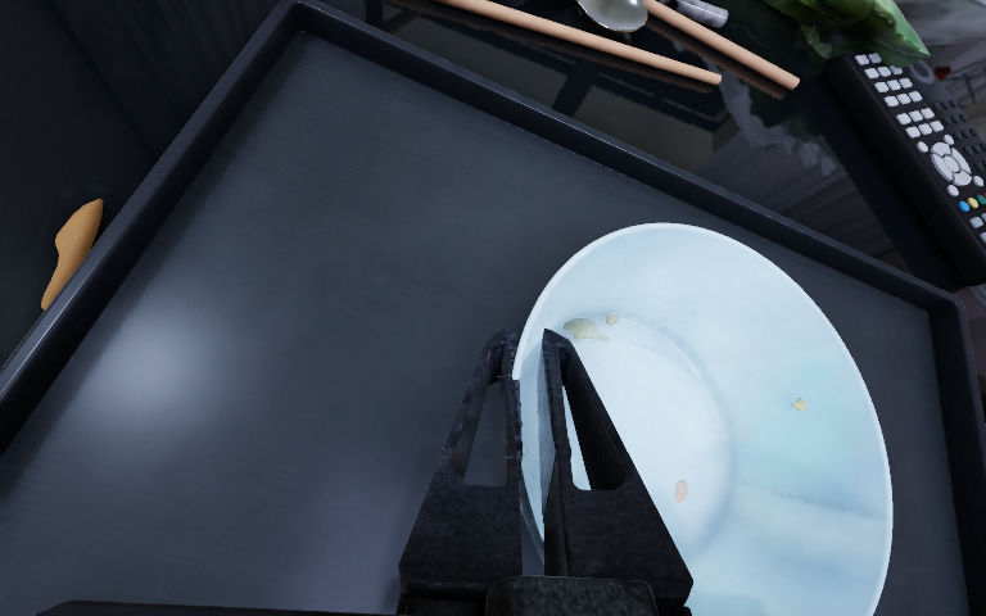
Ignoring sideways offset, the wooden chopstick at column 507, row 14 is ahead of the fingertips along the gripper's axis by 6.8in.
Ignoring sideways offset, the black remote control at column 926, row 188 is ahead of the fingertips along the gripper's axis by 6.9in.
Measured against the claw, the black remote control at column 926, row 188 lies right.
